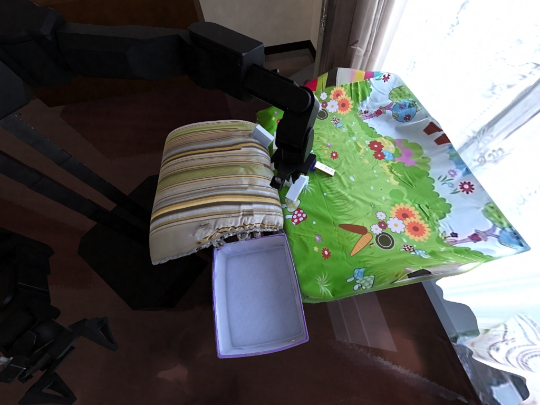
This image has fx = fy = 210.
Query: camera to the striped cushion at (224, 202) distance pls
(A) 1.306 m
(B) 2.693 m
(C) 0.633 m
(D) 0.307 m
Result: (C) 0.633 m
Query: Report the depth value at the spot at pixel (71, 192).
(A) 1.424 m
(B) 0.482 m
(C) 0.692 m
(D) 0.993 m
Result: (C) 0.692 m
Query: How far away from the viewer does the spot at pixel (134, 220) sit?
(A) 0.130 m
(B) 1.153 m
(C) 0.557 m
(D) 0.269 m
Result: (B) 1.153 m
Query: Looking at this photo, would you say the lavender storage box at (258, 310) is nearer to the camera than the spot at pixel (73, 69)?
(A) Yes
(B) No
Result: (B) No
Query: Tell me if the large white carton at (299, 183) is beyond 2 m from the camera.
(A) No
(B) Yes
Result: (A) No
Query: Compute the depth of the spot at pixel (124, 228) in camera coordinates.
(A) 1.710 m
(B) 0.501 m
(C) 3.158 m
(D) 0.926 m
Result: (D) 0.926 m
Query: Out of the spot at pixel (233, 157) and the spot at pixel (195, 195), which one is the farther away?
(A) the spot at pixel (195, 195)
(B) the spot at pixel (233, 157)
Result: (B) the spot at pixel (233, 157)
